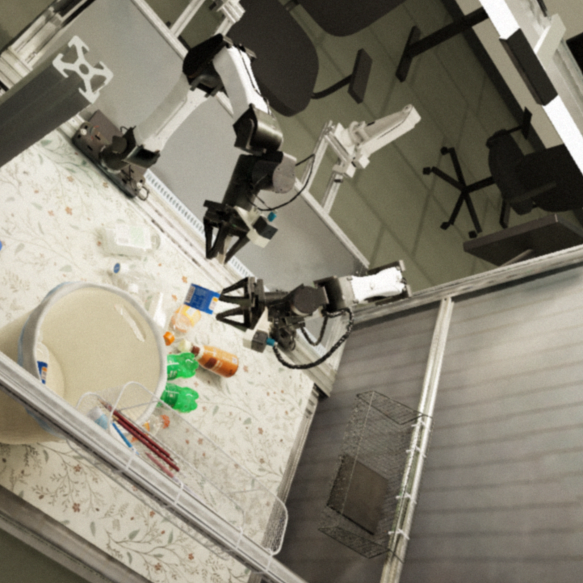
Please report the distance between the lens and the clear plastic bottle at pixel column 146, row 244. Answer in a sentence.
Measured from the camera, the clear plastic bottle at pixel column 146, row 244 is 5.6 feet away.
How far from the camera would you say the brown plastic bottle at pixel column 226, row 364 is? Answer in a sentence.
The distance between the lens and the brown plastic bottle at pixel column 226, row 364 is 5.9 feet.
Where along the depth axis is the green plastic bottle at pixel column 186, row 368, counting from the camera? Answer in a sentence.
From the lens, the green plastic bottle at pixel column 186, row 368 is about 5.6 feet away.
